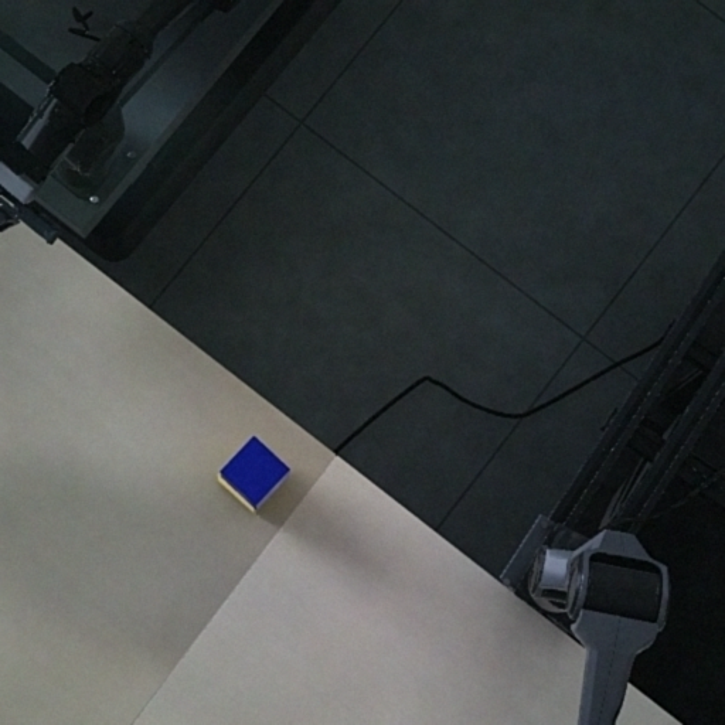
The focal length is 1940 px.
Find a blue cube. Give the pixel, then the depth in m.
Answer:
(265, 469), 2.312 m

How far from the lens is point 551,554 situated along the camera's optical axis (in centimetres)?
222.3

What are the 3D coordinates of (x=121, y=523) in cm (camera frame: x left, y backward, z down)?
(30.0, -241.2, 20.0)

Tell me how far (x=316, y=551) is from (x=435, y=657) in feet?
0.647

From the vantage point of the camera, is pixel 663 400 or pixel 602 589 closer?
pixel 602 589

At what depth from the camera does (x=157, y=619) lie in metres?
2.394

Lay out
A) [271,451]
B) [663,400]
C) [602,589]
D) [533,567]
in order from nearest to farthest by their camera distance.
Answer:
[602,589] → [533,567] → [271,451] → [663,400]

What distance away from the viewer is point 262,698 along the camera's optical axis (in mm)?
2384

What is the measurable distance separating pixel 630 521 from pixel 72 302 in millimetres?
753

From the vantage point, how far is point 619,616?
195.2cm

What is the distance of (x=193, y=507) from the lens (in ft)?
7.940

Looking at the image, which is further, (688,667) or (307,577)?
(688,667)

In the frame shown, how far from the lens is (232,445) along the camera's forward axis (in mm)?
2436

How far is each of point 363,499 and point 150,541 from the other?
270 mm

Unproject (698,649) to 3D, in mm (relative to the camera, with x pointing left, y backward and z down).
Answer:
(-515, -2975, 440)

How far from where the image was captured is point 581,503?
95.49 inches

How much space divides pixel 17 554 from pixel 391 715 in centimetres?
50.2

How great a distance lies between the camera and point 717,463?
8.094 ft
